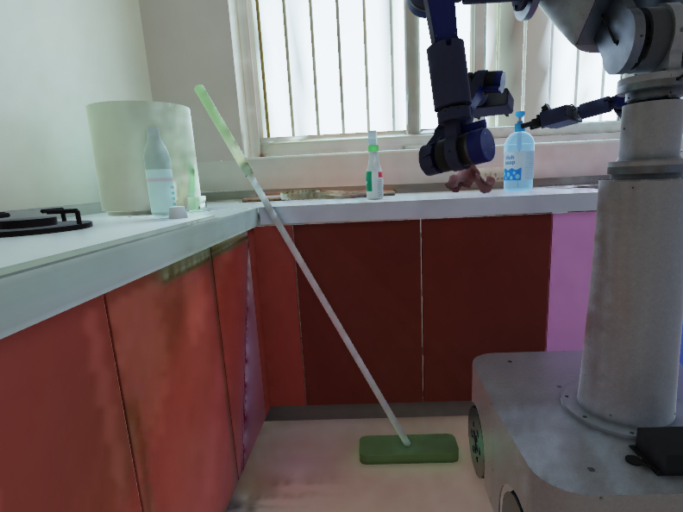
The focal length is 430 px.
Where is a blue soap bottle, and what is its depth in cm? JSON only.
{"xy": [524, 169], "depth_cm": 151.3}
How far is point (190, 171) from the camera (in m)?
1.277
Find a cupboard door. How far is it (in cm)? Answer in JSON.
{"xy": [504, 296], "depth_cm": 138.5}
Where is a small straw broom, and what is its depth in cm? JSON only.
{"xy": [298, 196], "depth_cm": 163.2}
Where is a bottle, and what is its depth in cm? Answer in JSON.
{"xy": [162, 177], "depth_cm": 112.6}
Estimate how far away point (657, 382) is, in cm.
84.7
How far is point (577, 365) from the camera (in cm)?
117.8
